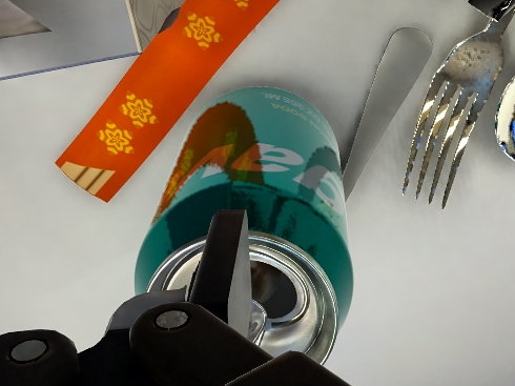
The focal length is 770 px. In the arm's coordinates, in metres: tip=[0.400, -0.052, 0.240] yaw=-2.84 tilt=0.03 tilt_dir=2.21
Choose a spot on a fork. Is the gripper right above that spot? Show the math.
Fork: at (462, 69)
Spot straight below the gripper: (380, 46)
Offset right in the picture ≈ 0.033 m
Offset up in the picture ≈ -0.010 m
Picture right, in the arm's axes = (cos(yaw), sin(yaw)) = (cos(-2.84), sin(-2.84)) = (-0.955, -0.297)
Picture up, in the arm's axes = (-sin(yaw), cos(yaw)) = (0.297, -0.955)
Move = offset right * picture right + offset up * picture up = 0.033 * (-0.955, -0.297) + (-0.010) * (0.297, -0.955) = (-0.034, 0.000) m
Target = tip + move = (0.400, -0.052) + (-0.034, 0.000) = (0.366, -0.052) m
Length of the move = sqrt((-0.034)^2 + 0.000^2) = 0.034 m
Lined up (within 0.02 m)? 0.034 >= 0.02, so no
